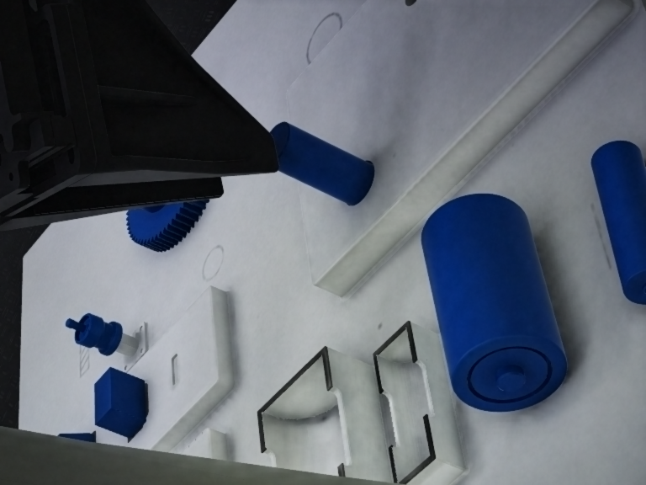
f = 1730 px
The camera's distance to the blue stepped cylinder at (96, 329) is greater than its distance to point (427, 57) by 0.118 meters.
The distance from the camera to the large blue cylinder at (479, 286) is 0.487 meters.
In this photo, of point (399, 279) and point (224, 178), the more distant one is point (224, 178).
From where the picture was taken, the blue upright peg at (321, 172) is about 0.584 meters away.
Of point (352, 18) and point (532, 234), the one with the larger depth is point (352, 18).
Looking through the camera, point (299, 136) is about 0.579 meters away.
